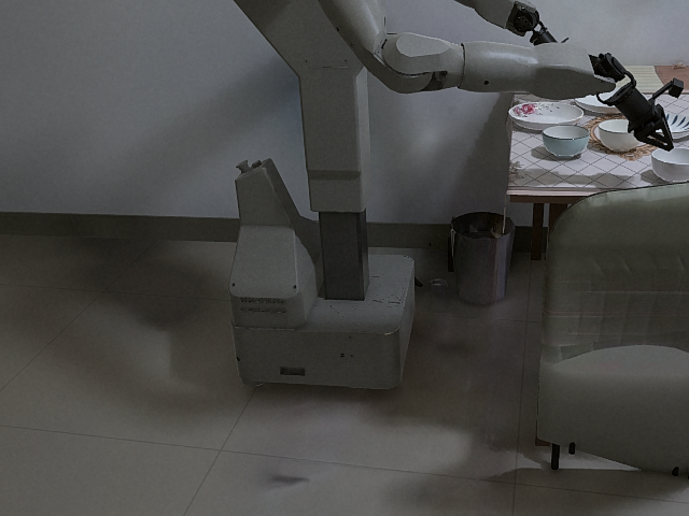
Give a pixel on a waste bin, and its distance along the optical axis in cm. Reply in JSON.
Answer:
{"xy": [484, 272], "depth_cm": 274.8}

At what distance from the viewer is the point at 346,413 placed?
90.99 inches

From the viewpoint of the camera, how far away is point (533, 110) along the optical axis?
7.557 feet

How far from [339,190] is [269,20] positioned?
19.43 inches

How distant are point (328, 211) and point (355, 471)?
2.369ft

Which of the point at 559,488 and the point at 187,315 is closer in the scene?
the point at 559,488

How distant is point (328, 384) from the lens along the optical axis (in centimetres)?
233.2

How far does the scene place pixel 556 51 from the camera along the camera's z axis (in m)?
1.661

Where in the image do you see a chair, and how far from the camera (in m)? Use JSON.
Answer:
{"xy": [673, 260], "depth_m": 1.545}

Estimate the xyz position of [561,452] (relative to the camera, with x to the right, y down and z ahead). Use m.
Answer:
(0.580, 0.520, 2.103)

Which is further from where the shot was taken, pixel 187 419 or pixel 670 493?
pixel 187 419

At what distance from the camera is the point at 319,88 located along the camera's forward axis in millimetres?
2095

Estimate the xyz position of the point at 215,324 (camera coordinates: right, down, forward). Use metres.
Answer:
(-0.453, 0.233, 2.810)

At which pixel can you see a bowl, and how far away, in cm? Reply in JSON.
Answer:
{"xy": [564, 135], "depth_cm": 202.9}

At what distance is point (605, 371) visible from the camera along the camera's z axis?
70.14 inches

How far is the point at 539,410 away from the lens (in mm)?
1917

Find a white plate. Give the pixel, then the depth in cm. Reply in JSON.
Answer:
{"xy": [531, 117], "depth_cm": 227.0}

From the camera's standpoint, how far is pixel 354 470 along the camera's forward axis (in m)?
2.093

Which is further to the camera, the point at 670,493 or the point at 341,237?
the point at 341,237

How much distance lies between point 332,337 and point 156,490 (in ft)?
2.027

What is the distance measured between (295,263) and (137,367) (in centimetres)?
70.3
